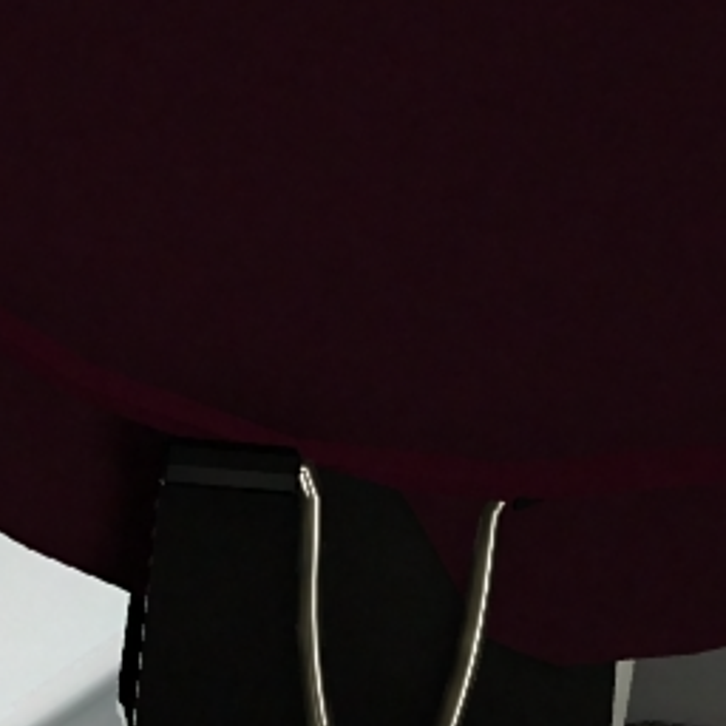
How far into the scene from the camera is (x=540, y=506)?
72mm

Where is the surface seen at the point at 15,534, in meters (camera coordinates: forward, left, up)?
(0.073, 0.014, -0.007)

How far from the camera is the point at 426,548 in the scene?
0.073 metres

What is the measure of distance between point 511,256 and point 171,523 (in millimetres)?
17

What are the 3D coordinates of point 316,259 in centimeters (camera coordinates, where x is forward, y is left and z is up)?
(7.1, 0.2, 0.4)

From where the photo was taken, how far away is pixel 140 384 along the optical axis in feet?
0.236

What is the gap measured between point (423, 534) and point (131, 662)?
0.014 meters

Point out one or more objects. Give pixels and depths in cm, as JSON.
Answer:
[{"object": "black binder clip", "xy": [293, 625], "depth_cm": 7.1}]

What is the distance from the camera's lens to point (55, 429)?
0.237 feet

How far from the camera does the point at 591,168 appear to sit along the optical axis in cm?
7.1

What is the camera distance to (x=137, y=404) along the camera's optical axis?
0.234 feet

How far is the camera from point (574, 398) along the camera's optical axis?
0.072 metres

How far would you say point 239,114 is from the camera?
0.232 feet
